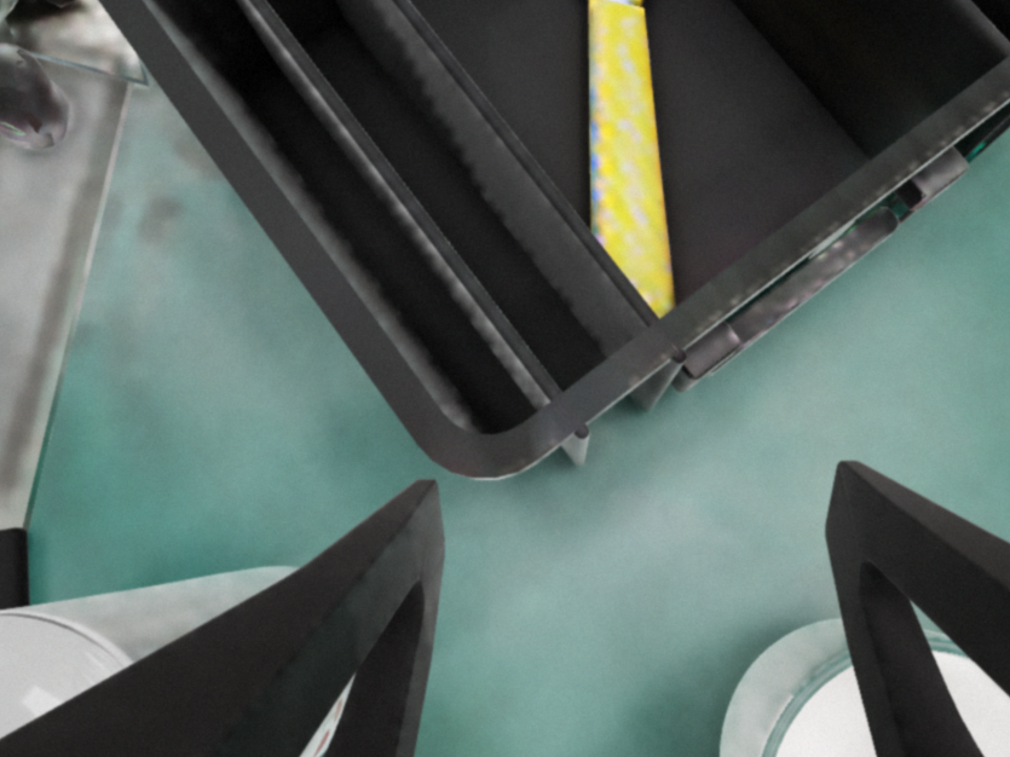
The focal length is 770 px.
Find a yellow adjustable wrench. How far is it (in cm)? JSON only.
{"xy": [616, 145], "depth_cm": 29.9}
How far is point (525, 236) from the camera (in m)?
0.281
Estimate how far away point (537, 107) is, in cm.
31.3
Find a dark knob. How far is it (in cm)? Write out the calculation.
Position in the image: (23, 121)
Edge pixels: (21, 48), (21, 146)
Size in the image = 146 - 48 = 98 px
Actual size ≈ 3.8 cm
Depth = focal length × actual size / size in the image = 770 × 3.8 / 98 = 29.9 cm
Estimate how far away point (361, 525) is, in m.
0.093
